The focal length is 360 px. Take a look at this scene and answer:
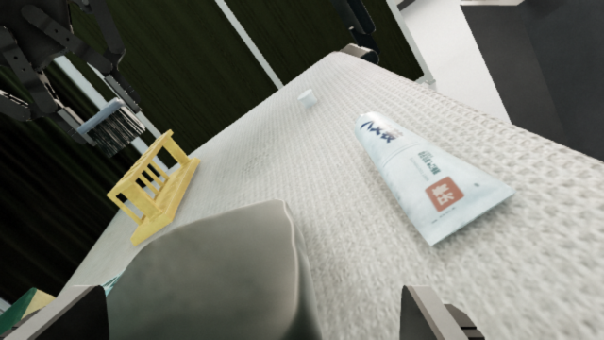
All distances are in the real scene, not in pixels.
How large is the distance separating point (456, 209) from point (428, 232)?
0.80 inches

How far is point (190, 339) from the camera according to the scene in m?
0.098

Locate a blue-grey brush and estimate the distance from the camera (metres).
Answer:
(117,122), 0.274 metres

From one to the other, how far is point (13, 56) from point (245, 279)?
10.75 inches

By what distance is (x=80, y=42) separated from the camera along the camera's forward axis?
0.289m

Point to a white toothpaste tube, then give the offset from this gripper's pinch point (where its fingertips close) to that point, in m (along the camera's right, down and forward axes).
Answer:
(451, 188), offset (0.102, -0.030, 0.103)

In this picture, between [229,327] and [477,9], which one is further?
[477,9]

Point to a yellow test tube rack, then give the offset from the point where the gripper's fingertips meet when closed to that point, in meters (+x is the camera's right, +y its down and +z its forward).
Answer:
[175, 184], offset (-0.207, -0.016, 0.519)

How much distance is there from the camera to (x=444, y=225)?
20.0 cm

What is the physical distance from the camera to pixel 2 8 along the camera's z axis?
0.889 feet

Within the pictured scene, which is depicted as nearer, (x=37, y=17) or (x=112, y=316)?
(x=112, y=316)

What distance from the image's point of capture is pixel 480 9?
1.573ft

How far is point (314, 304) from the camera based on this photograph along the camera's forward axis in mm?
118

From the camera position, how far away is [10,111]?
0.282 m

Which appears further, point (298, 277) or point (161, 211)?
point (161, 211)

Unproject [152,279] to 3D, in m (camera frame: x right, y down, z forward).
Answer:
(-0.071, 0.052, 0.171)

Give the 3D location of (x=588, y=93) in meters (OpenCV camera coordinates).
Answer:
(0.355, -0.094, 0.449)

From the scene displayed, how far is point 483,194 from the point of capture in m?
0.200

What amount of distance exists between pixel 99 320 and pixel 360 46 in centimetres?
172.7

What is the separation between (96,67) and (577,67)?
1.701ft
